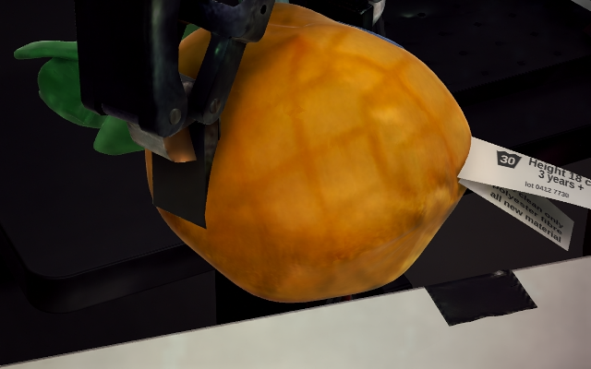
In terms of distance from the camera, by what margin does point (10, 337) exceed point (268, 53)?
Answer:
Around 1592mm, I think.
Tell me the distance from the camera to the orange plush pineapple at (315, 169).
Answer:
I'd estimate 490mm.
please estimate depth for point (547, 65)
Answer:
Somewhere near 1059mm.
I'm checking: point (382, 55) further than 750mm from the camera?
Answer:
no
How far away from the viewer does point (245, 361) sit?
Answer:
Estimated at 891mm.
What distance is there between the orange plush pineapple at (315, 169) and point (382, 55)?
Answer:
My estimate is 41mm.
